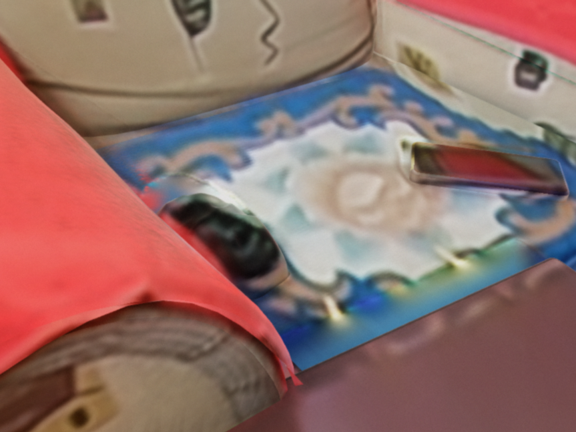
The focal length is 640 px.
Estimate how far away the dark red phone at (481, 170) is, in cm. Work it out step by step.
Physical size: about 16.6 cm
Edges: (409, 160), (566, 182)
Size in the image = sqrt((566 - 409)^2 + (182 - 160)^2) = 159 px
Depth = focal length * physical size / size in the image = 640 * 16.6 / 159 = 66.8 cm
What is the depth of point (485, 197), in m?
0.674
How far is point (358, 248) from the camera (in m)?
0.597
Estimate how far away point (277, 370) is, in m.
0.401
